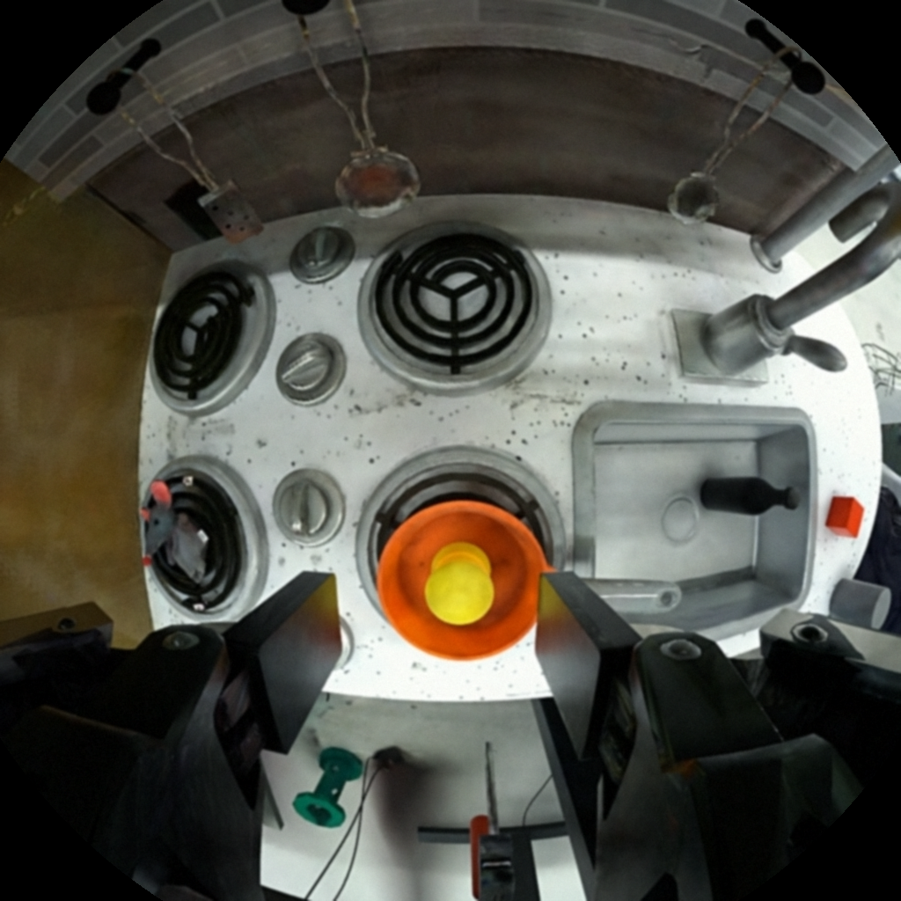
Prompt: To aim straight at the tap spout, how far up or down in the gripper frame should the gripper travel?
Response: Up 0.117 m

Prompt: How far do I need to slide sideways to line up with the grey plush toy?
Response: Left 0.194 m

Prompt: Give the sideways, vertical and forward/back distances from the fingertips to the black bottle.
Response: Right 0.232 m, up 0.008 m, forward 0.144 m

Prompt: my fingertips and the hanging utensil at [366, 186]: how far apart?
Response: 0.216 m

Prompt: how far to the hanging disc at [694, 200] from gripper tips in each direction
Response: Right 0.160 m, up 0.199 m, forward 0.079 m

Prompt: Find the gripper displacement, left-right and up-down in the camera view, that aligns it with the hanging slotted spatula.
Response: Left 0.135 m, up 0.189 m

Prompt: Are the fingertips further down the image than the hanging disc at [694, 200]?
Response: Yes

